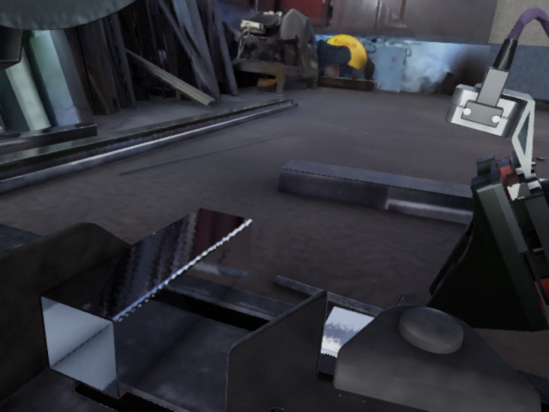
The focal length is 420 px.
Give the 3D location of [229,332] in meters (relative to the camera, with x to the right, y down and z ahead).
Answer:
(-0.023, 0.065, 0.215)

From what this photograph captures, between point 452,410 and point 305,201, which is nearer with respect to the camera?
point 452,410

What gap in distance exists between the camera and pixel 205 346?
203mm

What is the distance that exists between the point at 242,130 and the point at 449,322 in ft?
3.60

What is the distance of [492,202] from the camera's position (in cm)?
25.1

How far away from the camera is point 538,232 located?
0.823 ft

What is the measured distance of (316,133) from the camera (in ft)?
4.02

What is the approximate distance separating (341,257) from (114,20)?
1.27 metres

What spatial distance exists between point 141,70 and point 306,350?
2126 mm

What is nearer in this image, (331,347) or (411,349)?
(411,349)

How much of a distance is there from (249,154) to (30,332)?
76.0 centimetres

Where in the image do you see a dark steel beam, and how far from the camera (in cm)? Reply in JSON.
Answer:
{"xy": [396, 197], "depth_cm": 61.3}

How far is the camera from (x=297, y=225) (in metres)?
0.55

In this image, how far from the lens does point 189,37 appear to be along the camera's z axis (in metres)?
1.61

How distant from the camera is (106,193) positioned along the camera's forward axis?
607mm

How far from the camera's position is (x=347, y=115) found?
1.68 metres

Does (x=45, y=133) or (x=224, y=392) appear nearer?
(x=224, y=392)

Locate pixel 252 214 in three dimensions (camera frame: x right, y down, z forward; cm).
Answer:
(-3.0, 1.1, 57.3)
